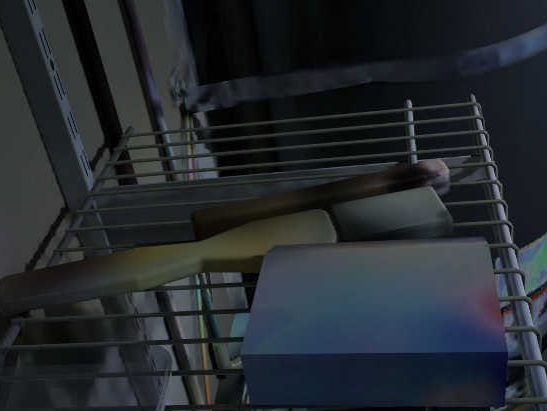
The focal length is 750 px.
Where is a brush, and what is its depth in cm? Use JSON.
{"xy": [81, 286], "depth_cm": 45.6}
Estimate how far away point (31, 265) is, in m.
0.542
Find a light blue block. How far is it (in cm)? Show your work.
Location: (372, 301)
Edges: (247, 321), (503, 321)
Apparent size = 503 − 247 = 256 px
Real size ≈ 11.9 cm
Distance = focal length × real size / apparent size = 750 × 11.9 / 256 = 34.9 cm
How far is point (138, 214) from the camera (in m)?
0.602
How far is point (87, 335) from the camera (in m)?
0.630
